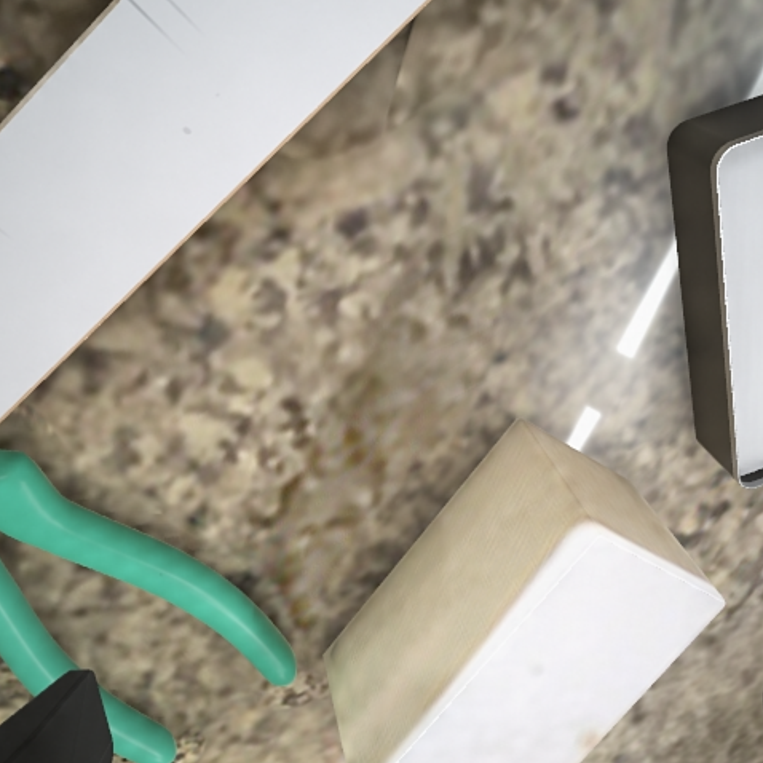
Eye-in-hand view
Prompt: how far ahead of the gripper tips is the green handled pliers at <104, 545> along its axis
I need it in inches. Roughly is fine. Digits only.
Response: 4

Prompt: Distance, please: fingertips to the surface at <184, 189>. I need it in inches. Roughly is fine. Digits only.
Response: 5

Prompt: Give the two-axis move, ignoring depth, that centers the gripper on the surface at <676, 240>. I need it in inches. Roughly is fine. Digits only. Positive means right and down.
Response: (3, 0)

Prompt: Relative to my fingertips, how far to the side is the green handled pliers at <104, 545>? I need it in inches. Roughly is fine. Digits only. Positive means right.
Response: -3

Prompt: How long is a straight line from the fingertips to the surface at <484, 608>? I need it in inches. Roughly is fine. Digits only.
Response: 5

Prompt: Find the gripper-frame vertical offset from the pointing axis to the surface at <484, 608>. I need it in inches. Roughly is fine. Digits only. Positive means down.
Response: 3

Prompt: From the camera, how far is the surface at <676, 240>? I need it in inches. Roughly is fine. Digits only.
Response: 10

